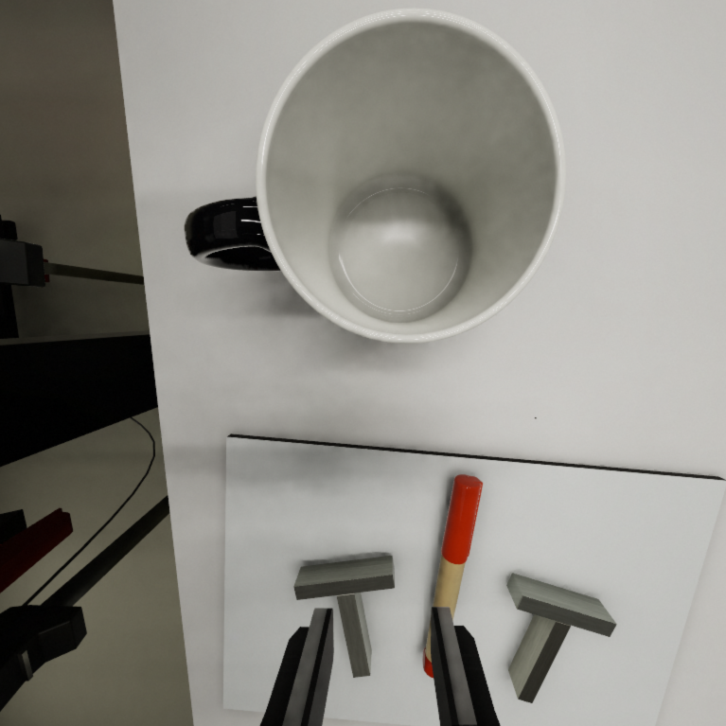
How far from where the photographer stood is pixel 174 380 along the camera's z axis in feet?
0.658

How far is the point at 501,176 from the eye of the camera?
0.358 feet

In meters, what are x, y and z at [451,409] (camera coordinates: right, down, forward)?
(0.055, 0.028, 0.187)

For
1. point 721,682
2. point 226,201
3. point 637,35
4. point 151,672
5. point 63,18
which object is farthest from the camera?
point 151,672

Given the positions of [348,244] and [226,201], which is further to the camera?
[348,244]

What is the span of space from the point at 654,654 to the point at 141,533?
14.58 inches

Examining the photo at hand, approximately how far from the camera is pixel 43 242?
3.155ft

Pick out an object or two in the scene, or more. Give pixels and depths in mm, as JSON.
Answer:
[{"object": "black cup", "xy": [364, 211], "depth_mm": 169}]

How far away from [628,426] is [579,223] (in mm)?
123

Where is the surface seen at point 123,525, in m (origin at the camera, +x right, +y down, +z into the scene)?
(-0.753, 0.524, 1.082)

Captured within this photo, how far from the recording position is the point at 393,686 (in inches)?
8.42

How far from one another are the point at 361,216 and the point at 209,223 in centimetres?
9.0

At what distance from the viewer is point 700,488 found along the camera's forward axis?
0.173 metres

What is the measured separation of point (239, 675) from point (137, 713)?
5.237ft

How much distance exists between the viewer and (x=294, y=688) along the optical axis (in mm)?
90

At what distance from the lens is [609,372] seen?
0.174 metres

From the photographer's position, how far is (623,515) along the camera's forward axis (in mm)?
180

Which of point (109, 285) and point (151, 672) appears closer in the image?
point (109, 285)
